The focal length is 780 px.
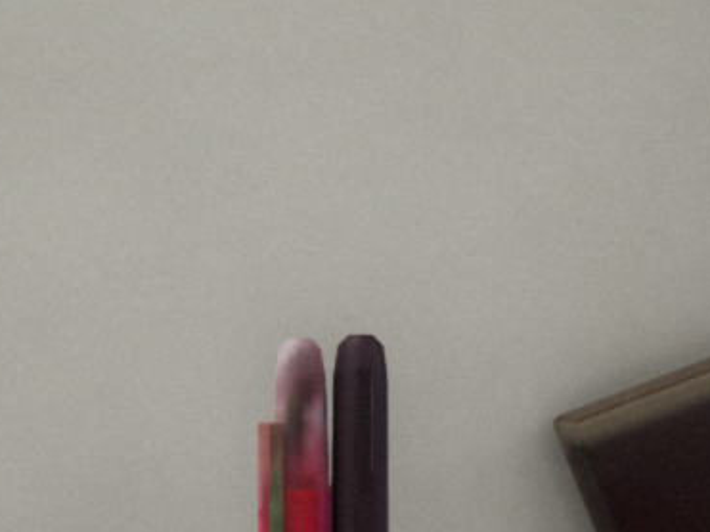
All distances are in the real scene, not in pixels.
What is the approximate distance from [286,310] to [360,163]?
44 mm

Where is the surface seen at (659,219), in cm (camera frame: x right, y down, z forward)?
(8.1, -1.2, 21.4)

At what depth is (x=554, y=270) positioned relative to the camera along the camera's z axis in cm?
21.3

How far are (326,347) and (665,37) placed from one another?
12.6 centimetres

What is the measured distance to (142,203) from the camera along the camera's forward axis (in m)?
0.207

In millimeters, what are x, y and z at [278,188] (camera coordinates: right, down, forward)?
(-21, -21, 210)

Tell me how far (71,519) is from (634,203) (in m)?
0.169

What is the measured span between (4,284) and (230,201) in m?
0.064

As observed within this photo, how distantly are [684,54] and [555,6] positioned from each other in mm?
37

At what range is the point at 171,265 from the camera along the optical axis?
0.672ft

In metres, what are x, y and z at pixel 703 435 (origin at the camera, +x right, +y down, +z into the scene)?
(0.081, 0.040, 0.185)

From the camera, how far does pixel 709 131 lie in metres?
0.220

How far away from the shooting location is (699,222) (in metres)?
0.215

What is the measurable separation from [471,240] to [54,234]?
11.1cm

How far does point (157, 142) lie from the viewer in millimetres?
210

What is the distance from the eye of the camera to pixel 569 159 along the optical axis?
0.216 m

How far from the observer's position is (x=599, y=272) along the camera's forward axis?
0.212 meters

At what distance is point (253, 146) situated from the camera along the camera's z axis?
0.211 metres
